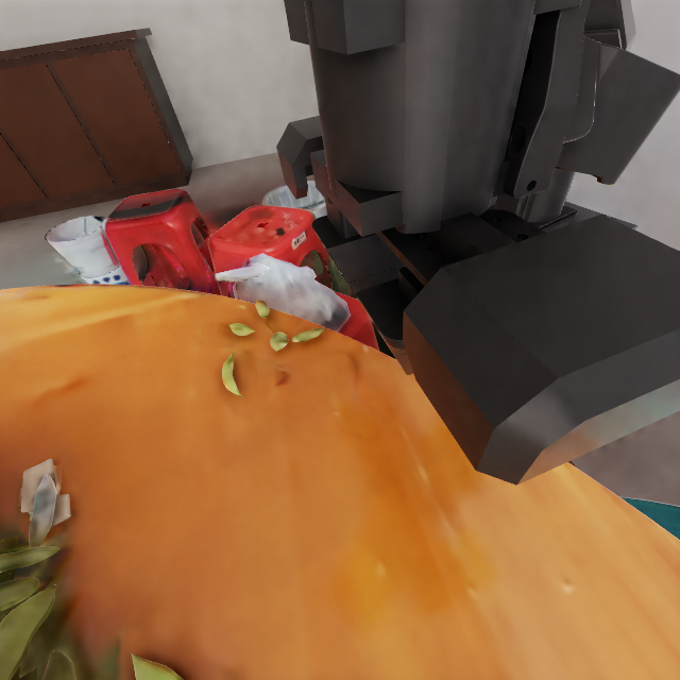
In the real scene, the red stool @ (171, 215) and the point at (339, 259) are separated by 132.7 centimeters, point to point.
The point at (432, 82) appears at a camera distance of 7.4 centimeters.
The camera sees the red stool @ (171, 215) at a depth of 123.8 centimeters.
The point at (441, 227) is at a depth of 9.9 centimeters.
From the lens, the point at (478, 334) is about 6.3 centimeters away.
